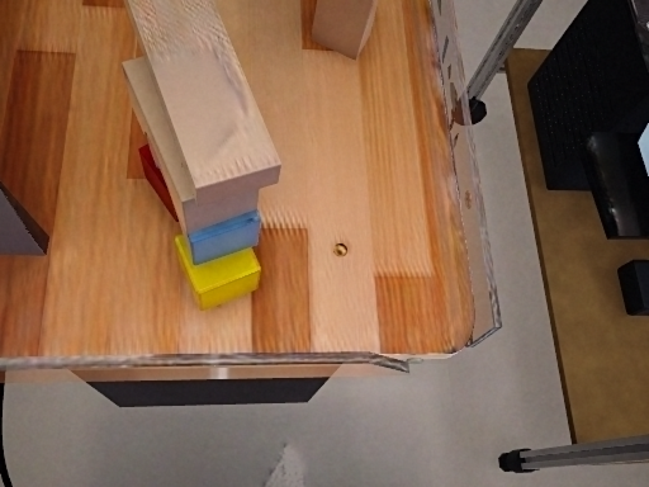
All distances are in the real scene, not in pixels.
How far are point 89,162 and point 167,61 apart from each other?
0.379ft

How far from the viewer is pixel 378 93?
1.137 feet

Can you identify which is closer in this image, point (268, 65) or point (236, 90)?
point (236, 90)

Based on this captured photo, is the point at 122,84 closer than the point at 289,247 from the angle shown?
No

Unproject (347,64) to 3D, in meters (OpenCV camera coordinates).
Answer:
(0.013, -0.101, 0.351)

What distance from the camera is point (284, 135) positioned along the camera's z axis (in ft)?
1.077

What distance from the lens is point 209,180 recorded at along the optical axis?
198 mm

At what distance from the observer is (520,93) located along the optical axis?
82.7 centimetres

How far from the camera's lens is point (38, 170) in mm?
302

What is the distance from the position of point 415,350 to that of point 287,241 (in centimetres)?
8.1

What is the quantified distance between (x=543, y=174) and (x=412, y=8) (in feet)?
1.545

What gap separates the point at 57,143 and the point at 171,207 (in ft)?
0.237

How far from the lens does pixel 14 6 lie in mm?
334

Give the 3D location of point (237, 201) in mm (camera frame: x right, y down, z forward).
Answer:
(-32, -16, 230)

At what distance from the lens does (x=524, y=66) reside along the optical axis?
84.4 cm

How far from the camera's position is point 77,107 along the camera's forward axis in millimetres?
317

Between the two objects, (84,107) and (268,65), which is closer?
(84,107)
